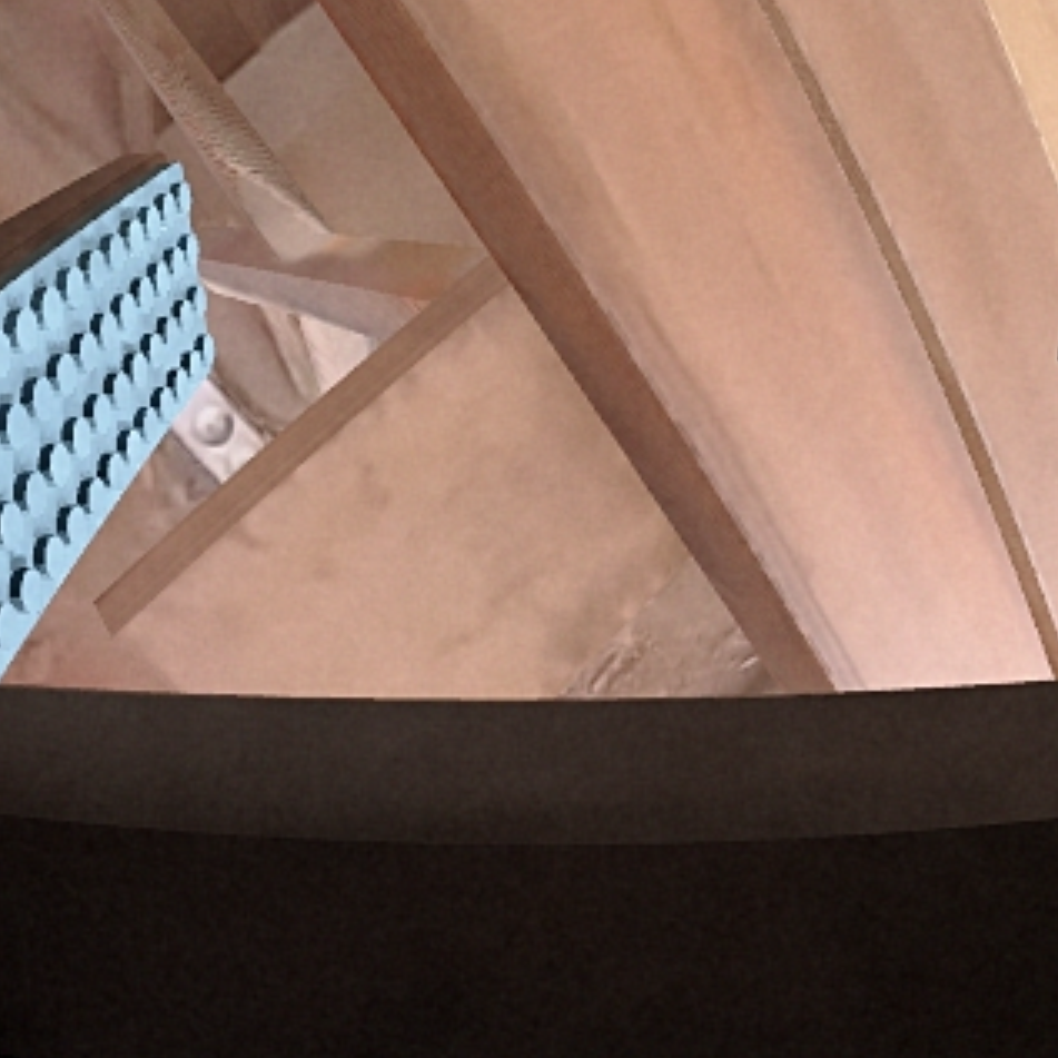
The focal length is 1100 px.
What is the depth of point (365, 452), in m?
0.319
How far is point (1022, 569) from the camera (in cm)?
45.4
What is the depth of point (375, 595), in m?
0.329
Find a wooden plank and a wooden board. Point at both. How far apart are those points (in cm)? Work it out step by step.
Wooden plank: pixel (802, 382), depth: about 34.6 cm
Wooden board: pixel (338, 555), depth: about 32.0 cm
Difference in the image plane: about 15.2 cm
Depth difference = 34.6 - 32.0 = 2.6 cm
Distance = sqrt(difference in the image plane^2 + depth difference^2) = sqrt(15.2^2 + 2.6^2) = 15.4 cm
